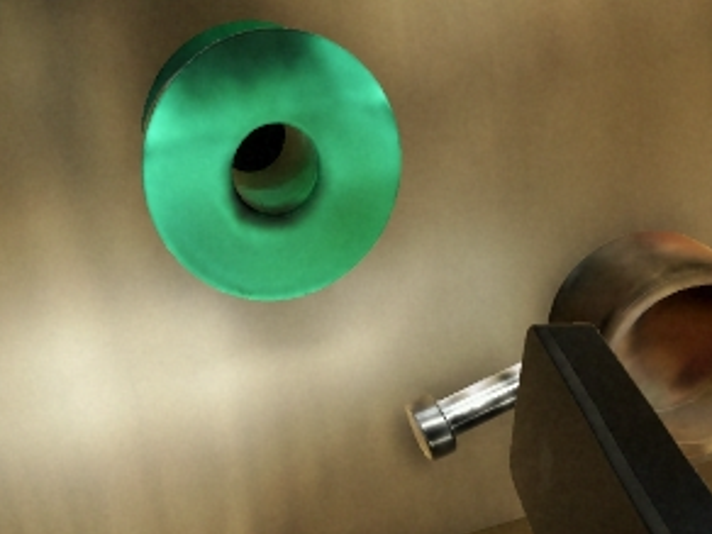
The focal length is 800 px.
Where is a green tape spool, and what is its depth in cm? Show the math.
Position in the image: (308, 91)
Endpoints: (271, 21), (271, 299)
Apparent span = 299 - 21 = 278 px
Real span: about 5.0 cm
Distance from the camera = focal length * real span / apparent span = 800 * 5.0 / 278 = 14.4 cm
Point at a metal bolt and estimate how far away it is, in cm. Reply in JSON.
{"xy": [435, 435], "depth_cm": 19.4}
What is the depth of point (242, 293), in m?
0.149
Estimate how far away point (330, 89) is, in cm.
14.4
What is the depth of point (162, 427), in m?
0.195
